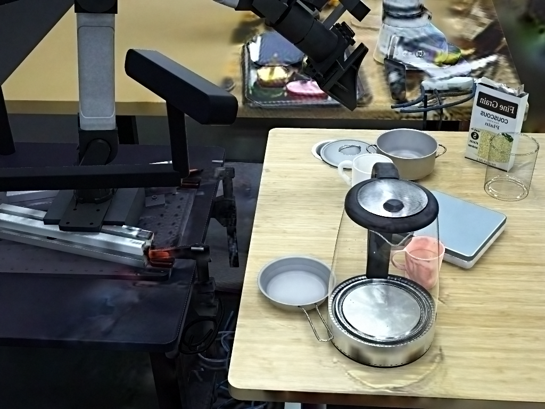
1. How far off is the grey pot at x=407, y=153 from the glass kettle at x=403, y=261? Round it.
0.6 m
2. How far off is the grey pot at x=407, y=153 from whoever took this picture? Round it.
1.5 m
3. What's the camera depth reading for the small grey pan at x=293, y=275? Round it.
1.2 m
